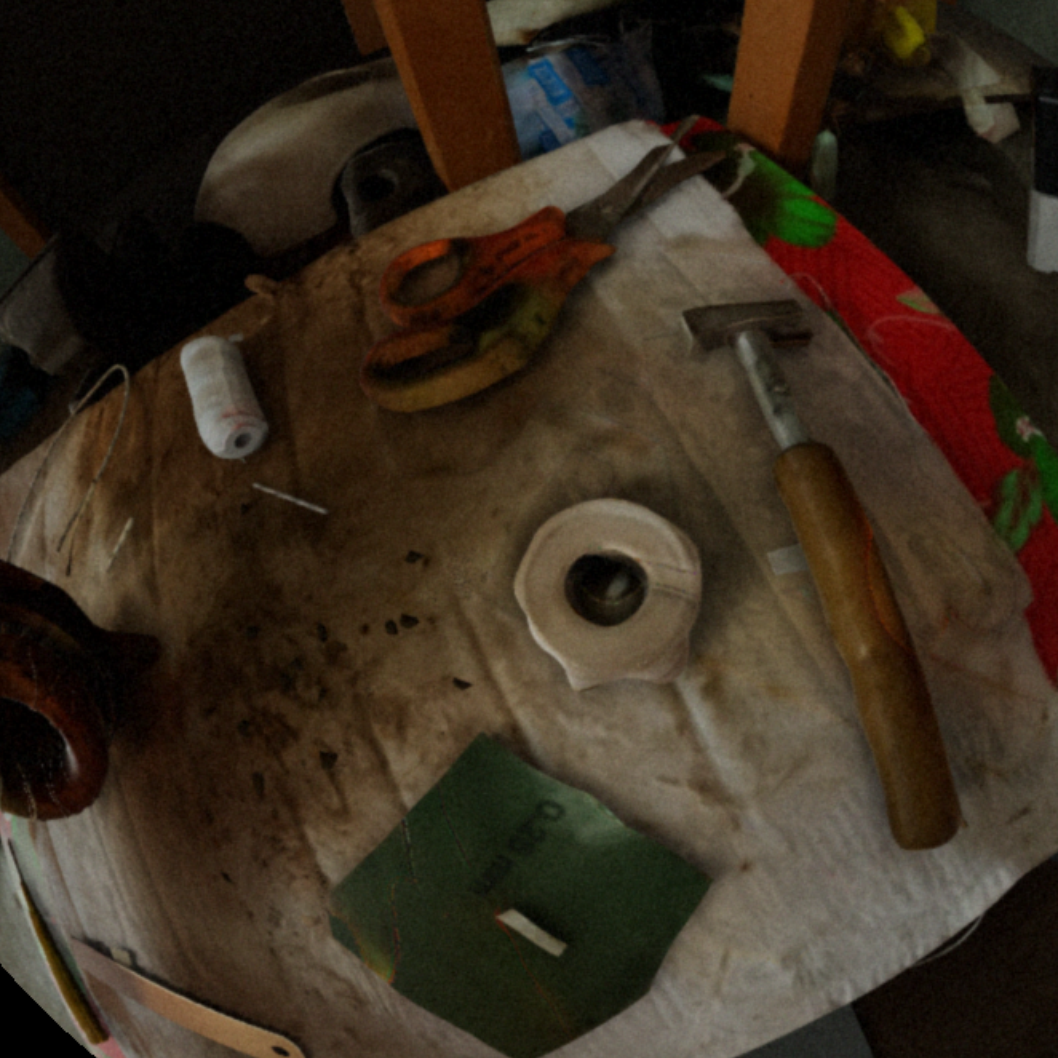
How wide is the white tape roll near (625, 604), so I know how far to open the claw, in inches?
About 2.3 inches
